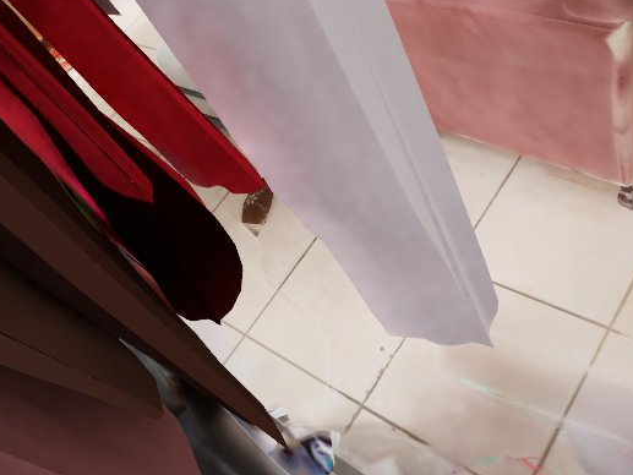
Depth comparison of the surface at (604, 156) and the dark brown garment at (50, 228): the farther is the surface at (604, 156).
The depth at the surface at (235, 404) is 0.727m.
Along the camera's viewing axis, the surface at (239, 89) is 0.696m out.
The camera's distance to the surface at (26, 130) comes out to 0.679m.
The estimated depth of the surface at (10, 304) from the camera is 0.523m.
The depth of the surface at (607, 67) is 0.975m.
